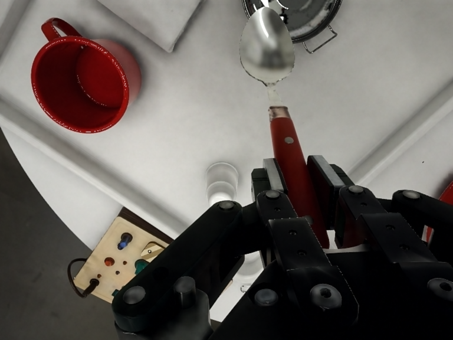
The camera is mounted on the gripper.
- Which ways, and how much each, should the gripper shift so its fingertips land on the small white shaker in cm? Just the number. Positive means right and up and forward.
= -3.9, -9.8, 19.5
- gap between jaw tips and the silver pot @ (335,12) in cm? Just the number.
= 22.6
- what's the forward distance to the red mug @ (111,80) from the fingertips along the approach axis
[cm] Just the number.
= 23.9
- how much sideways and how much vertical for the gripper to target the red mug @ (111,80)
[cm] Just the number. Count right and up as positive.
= -16.6, 0.9
